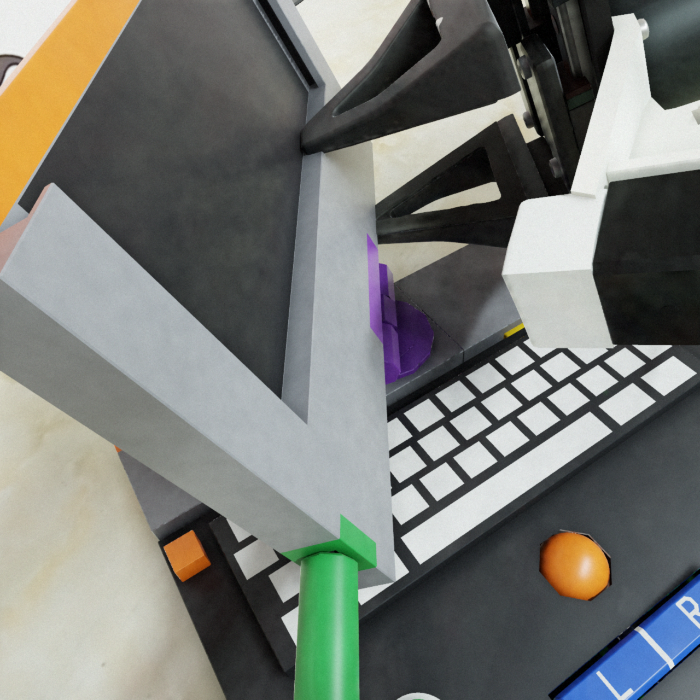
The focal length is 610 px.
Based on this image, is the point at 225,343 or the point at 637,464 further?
the point at 637,464

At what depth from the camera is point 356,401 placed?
16.7 cm

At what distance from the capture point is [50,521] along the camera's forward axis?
25.2 centimetres

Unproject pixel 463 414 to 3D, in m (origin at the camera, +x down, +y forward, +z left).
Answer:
(0.023, 0.213, -0.040)

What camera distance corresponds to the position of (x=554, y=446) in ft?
0.662

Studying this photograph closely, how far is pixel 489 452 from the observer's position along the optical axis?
0.202 meters

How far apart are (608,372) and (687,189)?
0.097 meters

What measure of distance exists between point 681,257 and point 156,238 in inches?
4.22

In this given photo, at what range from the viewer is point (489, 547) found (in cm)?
18.8

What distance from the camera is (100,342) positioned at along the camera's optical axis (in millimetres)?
87

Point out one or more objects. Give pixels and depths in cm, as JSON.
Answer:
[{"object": "green-handled rod", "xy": [325, 588], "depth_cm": 13.1}]

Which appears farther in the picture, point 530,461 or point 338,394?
point 530,461

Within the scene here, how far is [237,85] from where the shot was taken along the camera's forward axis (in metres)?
0.185

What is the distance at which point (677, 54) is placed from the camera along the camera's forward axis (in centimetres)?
17.7

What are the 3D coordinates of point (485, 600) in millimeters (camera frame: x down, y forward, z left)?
(74, 178, -40)

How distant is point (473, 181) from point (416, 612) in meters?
0.170

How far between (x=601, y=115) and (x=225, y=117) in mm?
100

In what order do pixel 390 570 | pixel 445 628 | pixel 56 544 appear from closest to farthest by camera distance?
pixel 390 570, pixel 445 628, pixel 56 544
